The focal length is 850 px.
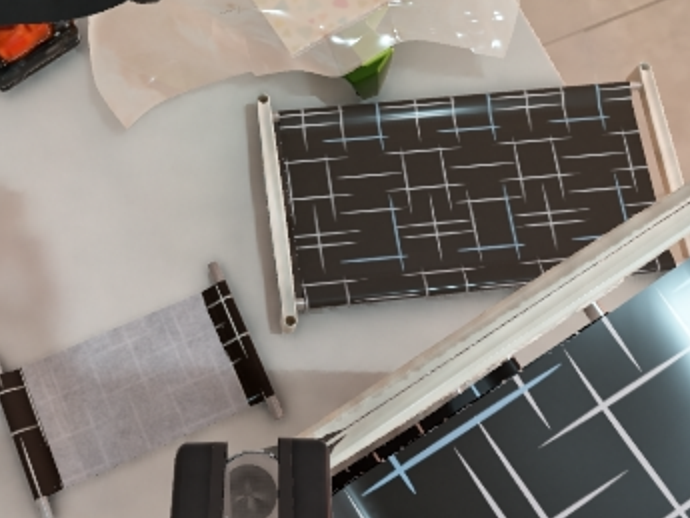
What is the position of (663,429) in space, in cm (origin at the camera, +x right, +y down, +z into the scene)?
(11.5, 6.2, 32.3)

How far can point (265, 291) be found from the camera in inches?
35.79

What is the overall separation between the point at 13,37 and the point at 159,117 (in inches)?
7.02

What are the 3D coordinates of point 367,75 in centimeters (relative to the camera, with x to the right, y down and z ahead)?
(2.2, -19.7, 91.6)

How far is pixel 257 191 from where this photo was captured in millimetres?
940

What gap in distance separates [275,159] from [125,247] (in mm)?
189

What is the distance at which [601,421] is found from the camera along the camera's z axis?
0.322 meters

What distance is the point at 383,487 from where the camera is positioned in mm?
310

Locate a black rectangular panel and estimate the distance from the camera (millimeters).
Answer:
(461, 193), 941 millimeters

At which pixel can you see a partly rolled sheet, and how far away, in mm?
(161, 391), 866 mm

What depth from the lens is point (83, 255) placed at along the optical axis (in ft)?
2.955

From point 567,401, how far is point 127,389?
62.8cm

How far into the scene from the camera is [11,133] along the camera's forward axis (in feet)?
3.057

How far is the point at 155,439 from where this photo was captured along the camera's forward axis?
852 millimetres

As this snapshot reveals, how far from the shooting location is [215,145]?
3.118ft

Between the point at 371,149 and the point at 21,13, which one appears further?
the point at 371,149

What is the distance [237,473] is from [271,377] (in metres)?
0.747
